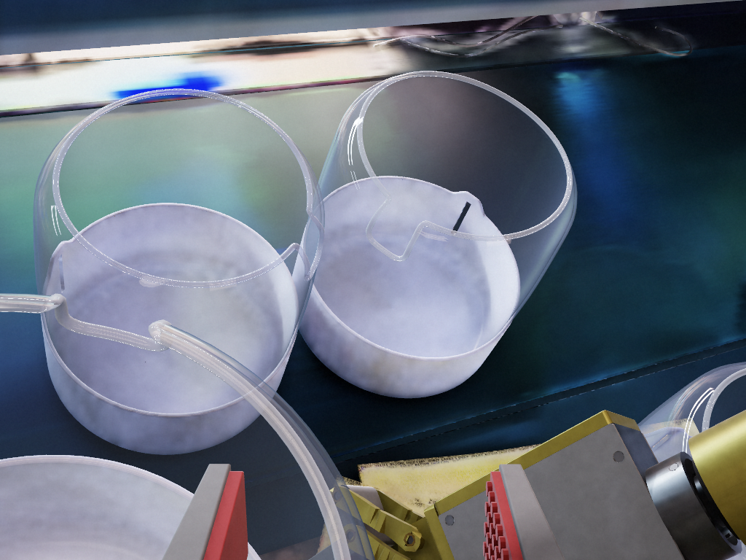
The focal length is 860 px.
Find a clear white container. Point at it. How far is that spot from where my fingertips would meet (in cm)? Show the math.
Where the fingertips would meet: pixel (365, 508), depth ~ 19.1 cm
Clear white container: pixel (380, 309), depth ~ 58.2 cm
Ahead = object depth - fingertip depth = 58.2 - 19.1 = 39.1 cm
Right of the fingertips ~ 0.7 cm
Down from the fingertips ~ -3.1 cm
Distance = sqrt(ahead**2 + right**2 + down**2) = sqrt(39.1**2 + 0.7**2 + (-3.1)**2) = 39.2 cm
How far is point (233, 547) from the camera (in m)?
0.172
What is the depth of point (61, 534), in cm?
36.0
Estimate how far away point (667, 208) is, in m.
0.889
